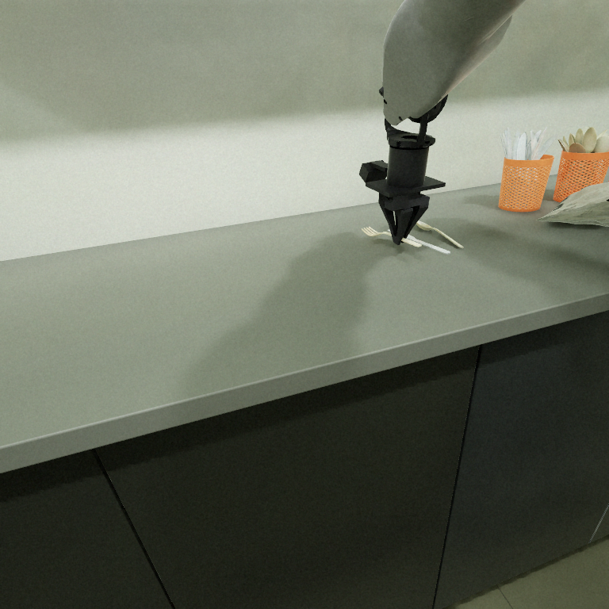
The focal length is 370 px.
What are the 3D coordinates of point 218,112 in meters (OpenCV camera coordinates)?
(-0.183, -0.406, 0.777)

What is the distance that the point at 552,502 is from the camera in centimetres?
73.4

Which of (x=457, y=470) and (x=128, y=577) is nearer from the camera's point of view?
(x=128, y=577)

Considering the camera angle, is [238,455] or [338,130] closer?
[238,455]

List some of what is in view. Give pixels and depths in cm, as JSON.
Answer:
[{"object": "orange cup", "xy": [527, 163], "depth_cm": 74.4}, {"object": "pouch", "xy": [595, 210], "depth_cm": 59.2}]

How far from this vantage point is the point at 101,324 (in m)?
0.495

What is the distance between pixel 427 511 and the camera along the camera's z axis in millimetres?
606

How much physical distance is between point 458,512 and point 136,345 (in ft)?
1.972

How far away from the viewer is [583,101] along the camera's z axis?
102.5 cm

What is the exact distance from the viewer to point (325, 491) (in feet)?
1.652

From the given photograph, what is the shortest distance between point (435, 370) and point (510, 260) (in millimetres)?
248

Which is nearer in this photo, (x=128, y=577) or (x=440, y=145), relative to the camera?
(x=128, y=577)

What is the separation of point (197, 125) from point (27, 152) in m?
0.328

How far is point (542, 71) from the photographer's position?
951 millimetres

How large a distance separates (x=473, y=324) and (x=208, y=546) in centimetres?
44.2

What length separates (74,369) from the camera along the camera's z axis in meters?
0.409

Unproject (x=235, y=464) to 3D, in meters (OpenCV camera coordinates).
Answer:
(-0.082, 0.188, 0.431)

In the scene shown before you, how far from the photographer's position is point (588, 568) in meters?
0.940
